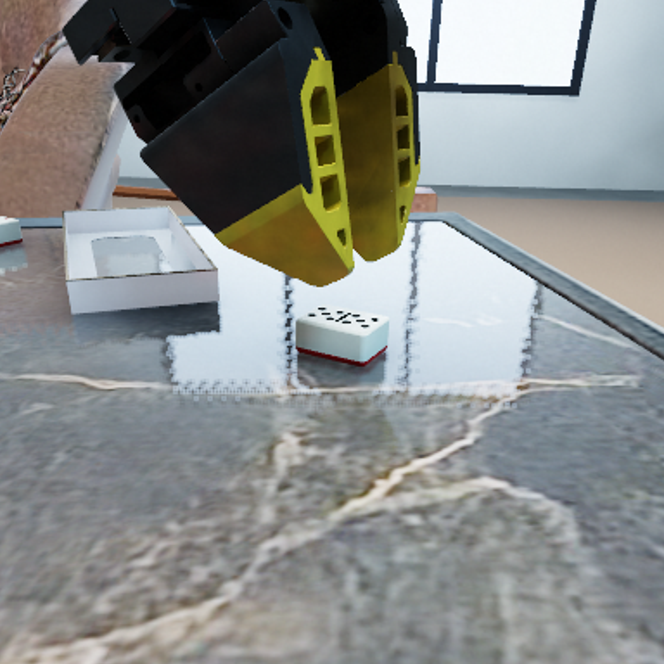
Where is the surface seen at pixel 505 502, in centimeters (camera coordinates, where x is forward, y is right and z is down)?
(15.8, 4.3, 4.2)

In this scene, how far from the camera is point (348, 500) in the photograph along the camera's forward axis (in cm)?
15.7

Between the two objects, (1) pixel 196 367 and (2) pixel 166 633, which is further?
(1) pixel 196 367

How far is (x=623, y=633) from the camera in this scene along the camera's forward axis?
4.69 inches

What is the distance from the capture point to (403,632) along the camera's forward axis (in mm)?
118

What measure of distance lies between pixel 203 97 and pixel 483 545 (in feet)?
0.482

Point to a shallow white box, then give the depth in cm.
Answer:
[135, 253], 36.9 cm

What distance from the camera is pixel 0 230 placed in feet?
1.222

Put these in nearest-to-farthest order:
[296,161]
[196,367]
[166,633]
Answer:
[166,633]
[296,161]
[196,367]

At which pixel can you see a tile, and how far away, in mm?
[324, 336], 235 mm

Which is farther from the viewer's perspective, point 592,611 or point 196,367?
point 196,367

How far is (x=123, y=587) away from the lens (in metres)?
0.127

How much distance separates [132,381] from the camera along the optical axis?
218 mm

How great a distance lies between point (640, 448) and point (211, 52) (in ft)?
0.536

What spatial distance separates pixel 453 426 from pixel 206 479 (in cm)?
7.6

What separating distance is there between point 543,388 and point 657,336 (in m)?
0.079

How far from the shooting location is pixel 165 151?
204 mm

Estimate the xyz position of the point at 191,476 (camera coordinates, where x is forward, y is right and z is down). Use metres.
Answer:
(0.166, -0.036, 0.037)

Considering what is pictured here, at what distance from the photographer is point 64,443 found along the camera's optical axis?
17.9cm
